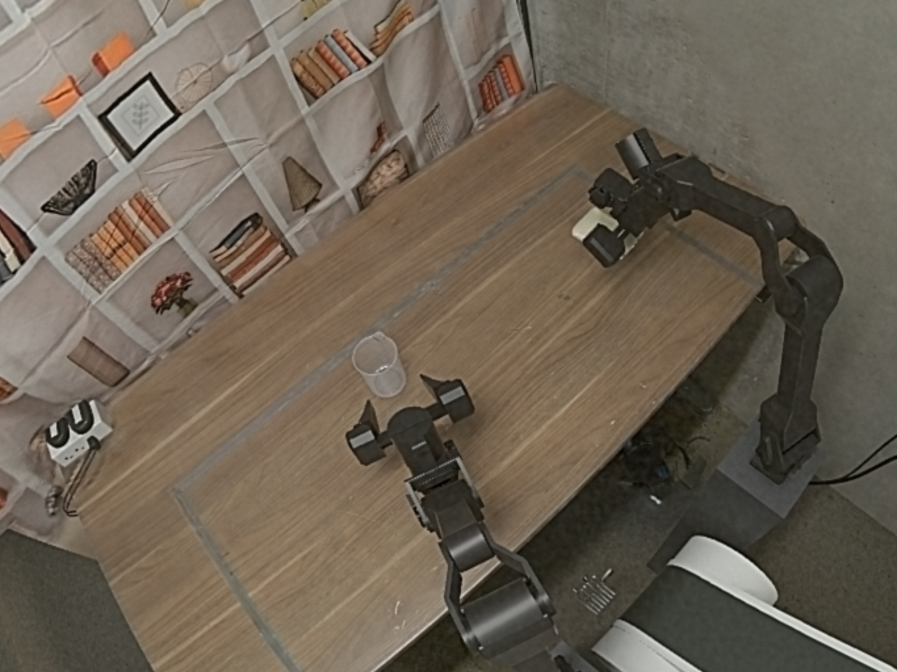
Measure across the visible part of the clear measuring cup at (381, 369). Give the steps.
Actual size ≈ 11.0 cm
Edges: (365, 337), (394, 394)
Size in the image = sqrt((394 - 365)^2 + (394 - 337)^2) = 64 px
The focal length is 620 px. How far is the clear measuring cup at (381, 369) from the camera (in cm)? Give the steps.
Depth = focal length * actual size / size in the image = 620 * 11.0 / 64 = 106.6 cm
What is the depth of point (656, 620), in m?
0.909
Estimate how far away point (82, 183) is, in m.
0.798
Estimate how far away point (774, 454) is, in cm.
80.5
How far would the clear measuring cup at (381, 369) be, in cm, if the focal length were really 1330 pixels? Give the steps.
Depth = focal length * actual size / size in the image = 1330 * 11.0 / 64 = 228.6 cm
